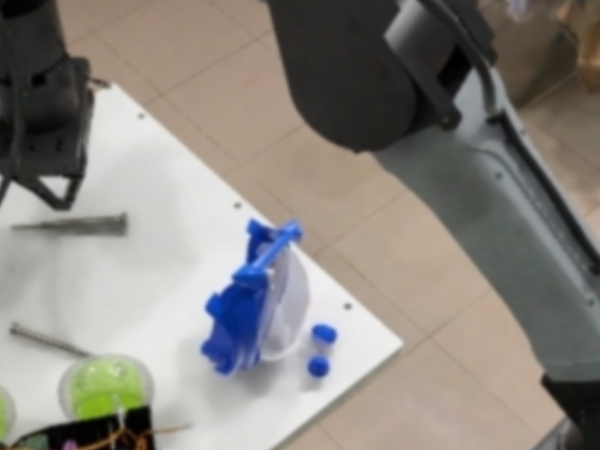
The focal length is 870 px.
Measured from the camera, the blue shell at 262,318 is 0.61 m away.
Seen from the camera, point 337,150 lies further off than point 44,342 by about 1.48 m.
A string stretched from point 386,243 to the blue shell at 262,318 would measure 1.39 m.
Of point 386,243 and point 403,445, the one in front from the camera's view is point 403,445.
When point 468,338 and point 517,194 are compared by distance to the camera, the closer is point 517,194.
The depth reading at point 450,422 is 1.72 m.
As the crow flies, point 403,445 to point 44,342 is 1.13 m.
